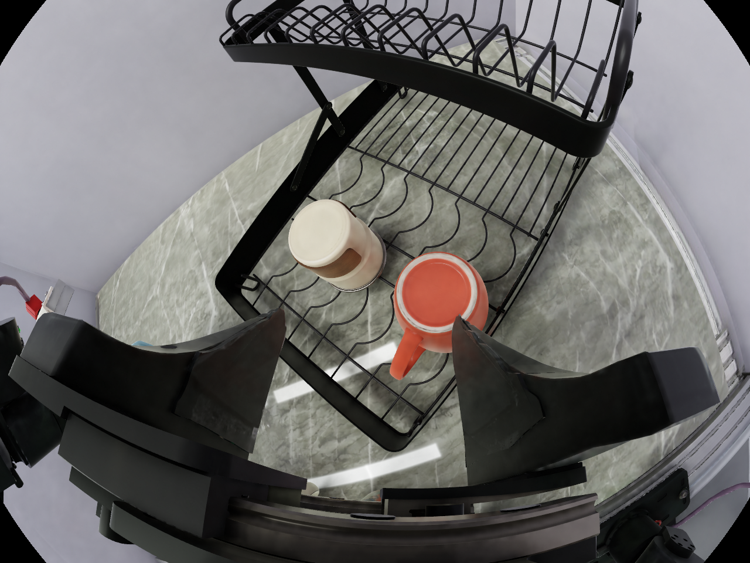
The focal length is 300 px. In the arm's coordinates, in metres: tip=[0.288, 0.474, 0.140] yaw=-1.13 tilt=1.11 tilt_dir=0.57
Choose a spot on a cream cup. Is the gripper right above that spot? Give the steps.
Cream cup: pixel (347, 238)
Spot straight below the gripper: (403, 329)
Offset right in the picture ≈ -0.048 m
Offset up in the picture ≈ 0.074 m
Picture right, in the arm's axes = (cos(yaw), sin(yaw)) = (cos(-1.13), sin(-1.13)) = (0.427, -0.904)
Picture up, in the arm's axes = (-sin(yaw), cos(yaw)) = (0.904, 0.427)
Move = offset right × picture right + offset up × picture up = -0.048 × (0.427, -0.904) + 0.074 × (0.904, 0.427) = (0.046, 0.075) m
New position = tip + move = (0.288, 0.474) + (0.046, 0.075) = (0.334, 0.549) m
Distance to move = √(0.046² + 0.075²) = 0.088 m
Lined up (within 0.02 m)? 0.088 ≥ 0.02, so no
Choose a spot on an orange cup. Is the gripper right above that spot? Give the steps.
Orange cup: pixel (432, 298)
Spot straight below the gripper: (403, 329)
Offset right in the picture ≈ 0.025 m
Offset up in the picture ≈ 0.019 m
Picture right, in the arm's axes = (cos(yaw), sin(yaw)) = (cos(-1.13), sin(-1.13)) = (0.427, -0.904)
Picture up, in the arm's axes = (-sin(yaw), cos(yaw)) = (0.904, 0.427)
Move = offset right × picture right + offset up × picture up = 0.025 × (0.427, -0.904) + 0.019 × (0.904, 0.427) = (0.028, -0.014) m
New position = tip + move = (0.288, 0.474) + (0.028, -0.014) = (0.316, 0.460) m
Distance to move = √(0.028² + (-0.014)²) = 0.031 m
Lined up (within 0.02 m)? 0.031 ≥ 0.02, so no
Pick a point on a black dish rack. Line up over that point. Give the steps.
Black dish rack: pixel (317, 158)
Spot straight below the gripper: (403, 329)
Offset right in the picture ≈ -0.122 m
Offset up in the picture ≈ 0.211 m
Picture right, in the arm's axes = (cos(yaw), sin(yaw)) = (cos(-1.13), sin(-1.13)) = (0.427, -0.904)
Picture up, in the arm's axes = (-sin(yaw), cos(yaw)) = (0.904, 0.427)
Move = offset right × picture right + offset up × picture up = -0.122 × (0.427, -0.904) + 0.211 × (0.904, 0.427) = (0.139, 0.200) m
New position = tip + move = (0.288, 0.474) + (0.139, 0.200) = (0.427, 0.674) m
Distance to move = √(0.139² + 0.200²) = 0.244 m
Lined up already (within 0.02 m)? 0.244 ≥ 0.02, so no
